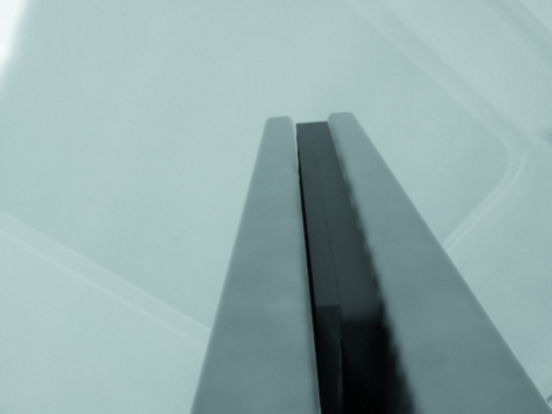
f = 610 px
* **point column 355, row 316 z distance from camera (cm):** 4.5
* **depth at point column 434, row 389 (cm):** 3.5
* **point column 272, row 192 camera depth (cm):** 6.4
* **sensor-to-point column 278, row 130 distance (cm):** 8.4
* **camera range to point column 490, row 360 (cm):** 3.6
* **depth of point column 319, row 171 (cm):** 7.1
